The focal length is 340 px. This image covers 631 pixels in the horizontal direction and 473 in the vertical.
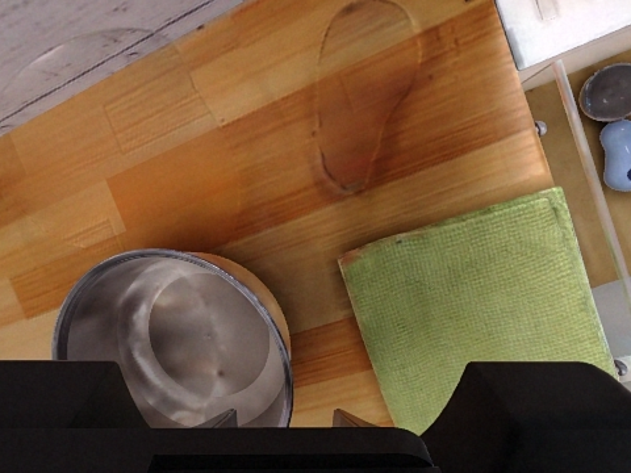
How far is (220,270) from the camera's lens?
136mm

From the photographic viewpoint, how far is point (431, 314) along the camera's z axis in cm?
16.7

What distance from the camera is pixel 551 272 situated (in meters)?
0.159

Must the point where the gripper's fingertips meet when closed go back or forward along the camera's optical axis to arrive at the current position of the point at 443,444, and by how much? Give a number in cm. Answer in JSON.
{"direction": "back", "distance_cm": 8.8}

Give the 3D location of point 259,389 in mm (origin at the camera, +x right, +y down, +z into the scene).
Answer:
(-32, 86, 190)

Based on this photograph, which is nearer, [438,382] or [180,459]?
[180,459]

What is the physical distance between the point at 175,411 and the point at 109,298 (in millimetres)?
77

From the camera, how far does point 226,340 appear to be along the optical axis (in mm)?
190

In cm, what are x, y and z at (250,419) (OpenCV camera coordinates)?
(-3.6, 10.0, 18.4)

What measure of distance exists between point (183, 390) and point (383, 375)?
11.7 centimetres

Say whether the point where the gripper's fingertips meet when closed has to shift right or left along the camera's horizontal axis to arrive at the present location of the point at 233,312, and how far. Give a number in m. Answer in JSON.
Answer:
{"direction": "left", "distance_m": 0.033}

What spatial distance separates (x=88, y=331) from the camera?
168 millimetres

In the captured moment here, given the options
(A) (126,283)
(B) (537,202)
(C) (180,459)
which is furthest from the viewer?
(A) (126,283)

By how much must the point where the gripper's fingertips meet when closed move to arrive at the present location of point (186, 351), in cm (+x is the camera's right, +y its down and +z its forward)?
(-6.2, -1.1, 4.8)

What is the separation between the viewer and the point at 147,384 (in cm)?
19.4

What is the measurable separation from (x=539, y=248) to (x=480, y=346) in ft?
0.169

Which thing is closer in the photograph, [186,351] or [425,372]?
[425,372]

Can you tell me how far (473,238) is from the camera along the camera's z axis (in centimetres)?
16.1

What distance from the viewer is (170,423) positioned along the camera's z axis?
18.6cm

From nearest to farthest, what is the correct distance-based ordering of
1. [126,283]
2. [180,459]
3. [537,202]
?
[180,459] < [537,202] < [126,283]

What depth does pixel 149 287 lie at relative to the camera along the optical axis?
189mm

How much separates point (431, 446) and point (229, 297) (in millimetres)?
142

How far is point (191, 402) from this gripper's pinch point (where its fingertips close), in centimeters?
8.1

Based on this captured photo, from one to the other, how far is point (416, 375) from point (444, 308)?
36 millimetres

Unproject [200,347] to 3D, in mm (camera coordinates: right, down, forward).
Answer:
(-67, 64, 192)

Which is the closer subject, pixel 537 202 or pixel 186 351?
pixel 537 202
